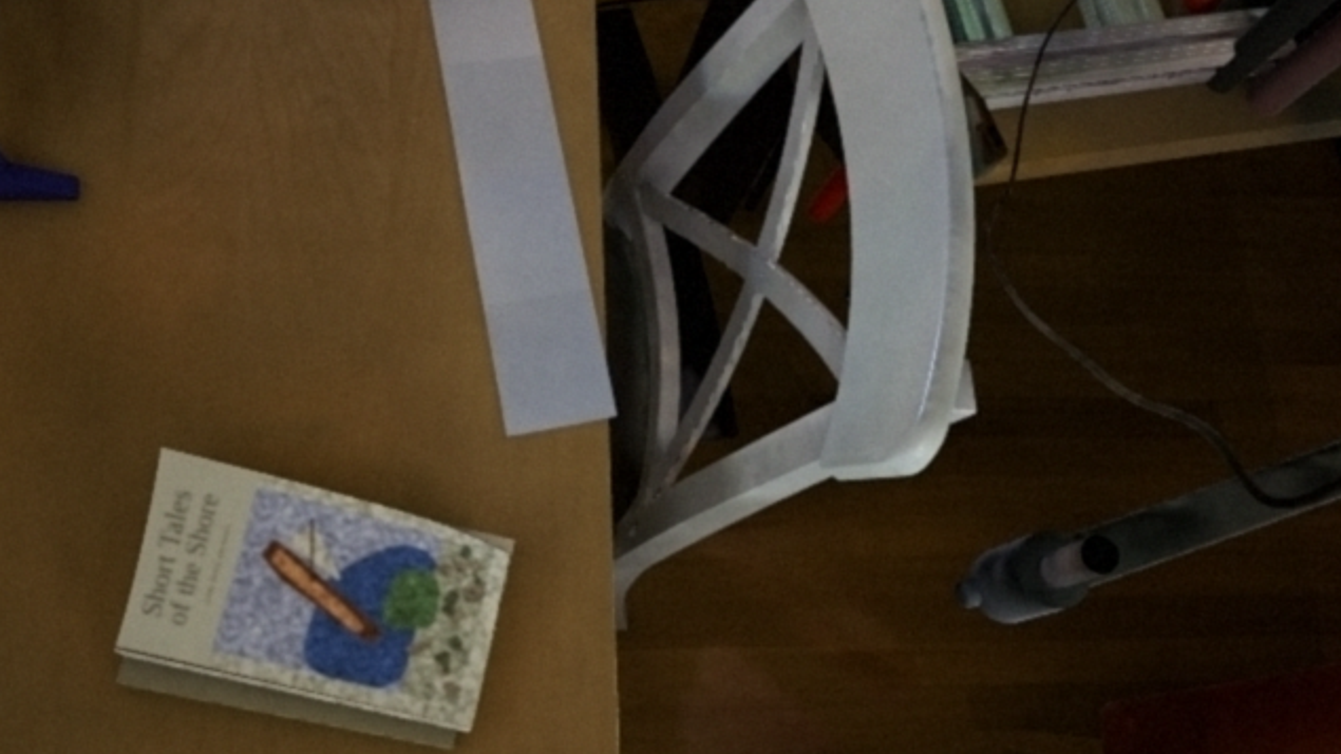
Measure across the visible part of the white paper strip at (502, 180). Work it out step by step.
True size ≈ 7.3 cm
Endpoints: (462, 188), (565, 169)
Size in pixels = √((565 - 462)² + (188 - 169)²) = 105 px
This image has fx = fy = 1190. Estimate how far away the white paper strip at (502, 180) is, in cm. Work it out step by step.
Depth = focal length · true size / size in pixels = 1190 · 7.3 / 105 = 82.7 cm
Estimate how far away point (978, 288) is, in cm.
172.4
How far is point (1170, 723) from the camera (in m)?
1.16
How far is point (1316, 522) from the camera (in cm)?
170.5
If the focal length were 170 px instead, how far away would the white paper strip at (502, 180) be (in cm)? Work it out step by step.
Depth = focal length · true size / size in pixels = 170 · 7.3 / 105 = 11.8 cm
